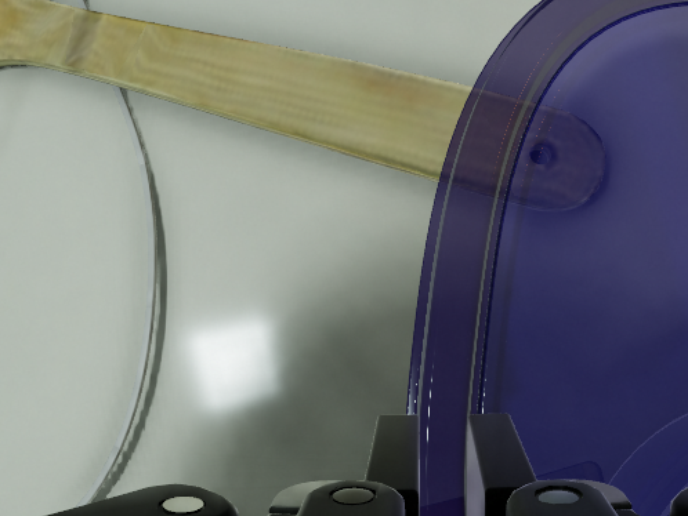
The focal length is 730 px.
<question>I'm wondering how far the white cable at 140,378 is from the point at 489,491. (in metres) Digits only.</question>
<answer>0.141</answer>
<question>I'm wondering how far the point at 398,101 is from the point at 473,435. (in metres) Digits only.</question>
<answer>0.112</answer>
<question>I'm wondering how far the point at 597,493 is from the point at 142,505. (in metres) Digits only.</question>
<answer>0.051</answer>
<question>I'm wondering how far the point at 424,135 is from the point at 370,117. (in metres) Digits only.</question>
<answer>0.016</answer>
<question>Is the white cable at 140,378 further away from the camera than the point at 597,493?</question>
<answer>Yes</answer>
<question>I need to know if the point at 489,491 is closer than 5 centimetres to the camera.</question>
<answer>No</answer>
